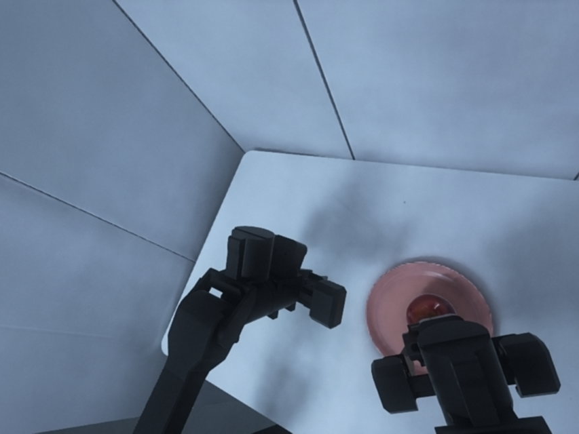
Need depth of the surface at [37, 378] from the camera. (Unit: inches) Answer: It's about 21.3 inches away.
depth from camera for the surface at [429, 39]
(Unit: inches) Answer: The depth is 17.0 inches.
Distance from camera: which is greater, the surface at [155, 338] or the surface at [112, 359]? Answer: The surface at [155, 338] lies farther out.
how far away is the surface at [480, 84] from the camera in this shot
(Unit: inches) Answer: Maybe 18.6 inches.
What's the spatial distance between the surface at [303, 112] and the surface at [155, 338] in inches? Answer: The distance is about 26.0 inches.
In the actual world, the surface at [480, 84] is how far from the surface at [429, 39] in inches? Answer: approx 4.2 inches
